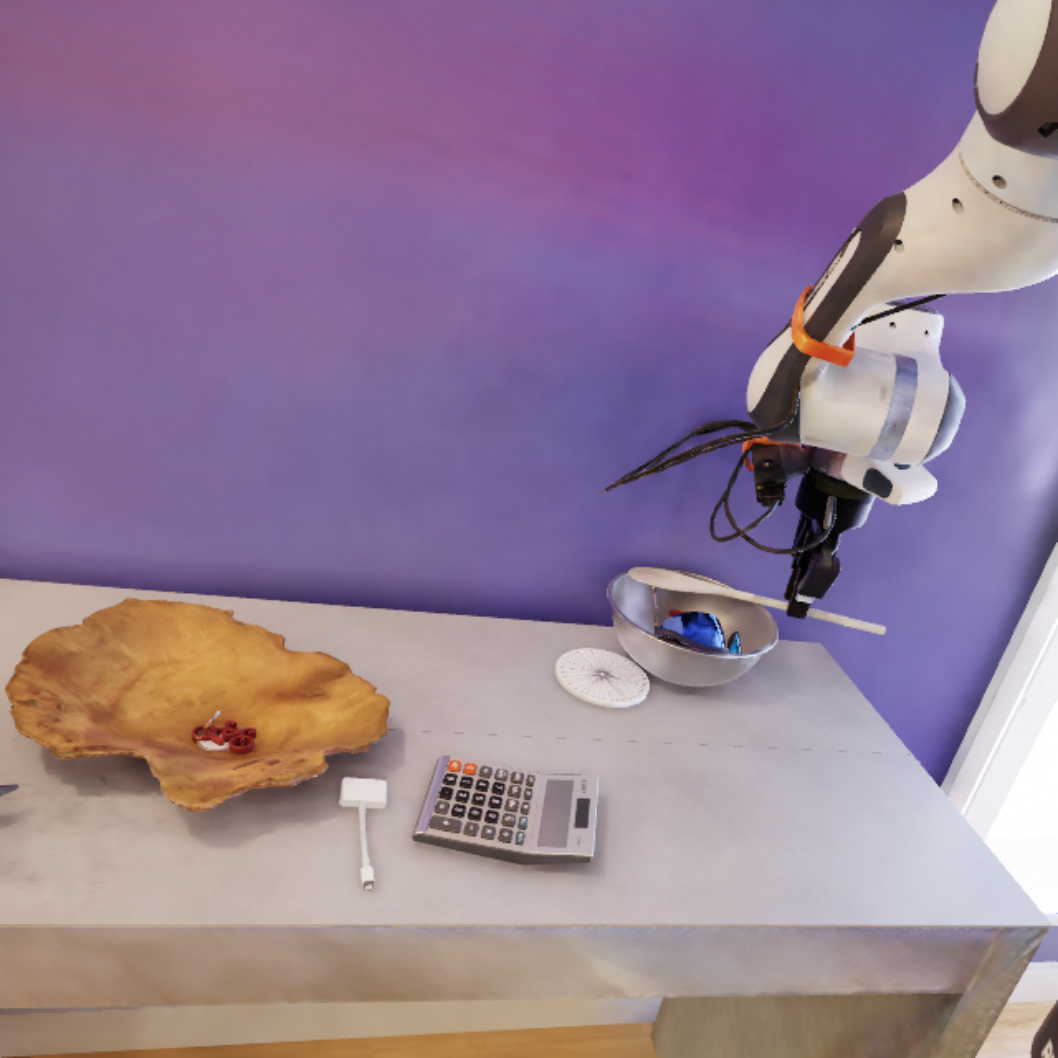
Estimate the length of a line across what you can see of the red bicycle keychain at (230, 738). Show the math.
Actual size ≈ 4.9 cm
Edge pixels: (202, 725), (252, 749)
Apparent size = √((252 − 202)² + (749 − 725)²) = 55 px
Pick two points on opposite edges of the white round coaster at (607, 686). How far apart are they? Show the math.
Actual size ≈ 10.4 cm
Edge pixels: (557, 662), (647, 693)
Apparent size = √((647 − 557)² + (693 − 662)²) = 95 px
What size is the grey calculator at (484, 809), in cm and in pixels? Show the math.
Actual size ≈ 14.3 cm
Edge pixels: (423, 802), (594, 824)
Apparent size = √((594 − 423)² + (824 − 802)²) = 172 px
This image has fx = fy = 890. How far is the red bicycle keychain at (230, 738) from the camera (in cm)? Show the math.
Depth = focal length × actual size / apparent size = 890 × 4.9 / 55 = 79.3 cm
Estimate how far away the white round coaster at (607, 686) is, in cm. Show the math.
Depth = focal length × actual size / apparent size = 890 × 10.4 / 95 = 97.4 cm
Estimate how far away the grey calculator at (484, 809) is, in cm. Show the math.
Depth = focal length × actual size / apparent size = 890 × 14.3 / 172 = 74.0 cm
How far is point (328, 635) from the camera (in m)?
0.963
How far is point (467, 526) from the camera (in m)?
1.024
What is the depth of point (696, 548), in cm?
109.5
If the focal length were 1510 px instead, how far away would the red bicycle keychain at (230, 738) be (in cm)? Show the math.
Depth = focal length × actual size / apparent size = 1510 × 4.9 / 55 = 134.5 cm
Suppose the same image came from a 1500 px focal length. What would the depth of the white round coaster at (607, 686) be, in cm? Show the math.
Depth = focal length × actual size / apparent size = 1500 × 10.4 / 95 = 164.2 cm
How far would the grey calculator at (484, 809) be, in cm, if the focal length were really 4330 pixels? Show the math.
Depth = focal length × actual size / apparent size = 4330 × 14.3 / 172 = 360.0 cm
